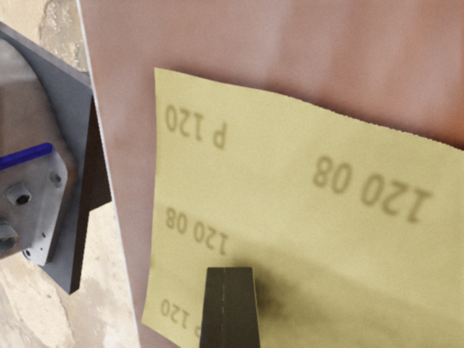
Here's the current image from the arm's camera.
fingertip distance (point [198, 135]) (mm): 49
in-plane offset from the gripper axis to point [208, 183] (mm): left by 6, then up by 33
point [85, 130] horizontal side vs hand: left
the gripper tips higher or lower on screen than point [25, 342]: higher
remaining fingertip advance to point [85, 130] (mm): 160
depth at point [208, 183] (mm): 93
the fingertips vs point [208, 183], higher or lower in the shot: lower
